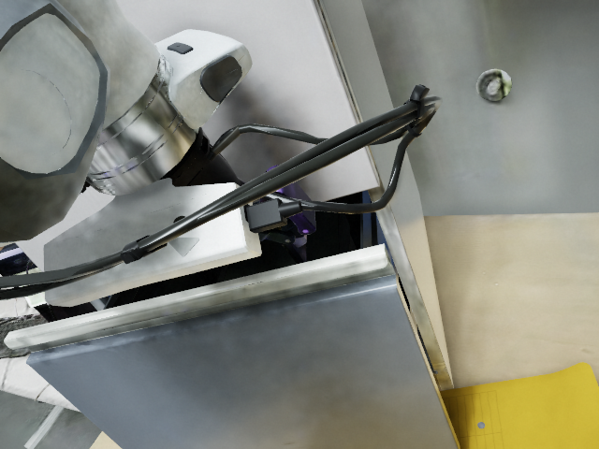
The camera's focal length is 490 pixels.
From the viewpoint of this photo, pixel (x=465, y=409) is 59.9 centimetres away.
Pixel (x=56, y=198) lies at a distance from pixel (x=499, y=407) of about 55.9 centimetres.
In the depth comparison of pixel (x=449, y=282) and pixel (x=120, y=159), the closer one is pixel (x=120, y=159).
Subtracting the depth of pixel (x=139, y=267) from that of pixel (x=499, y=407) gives 31.6 centimetres.
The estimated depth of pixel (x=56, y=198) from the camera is 19.7 centimetres.
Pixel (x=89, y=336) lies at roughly 47.9 centimetres from the camera.
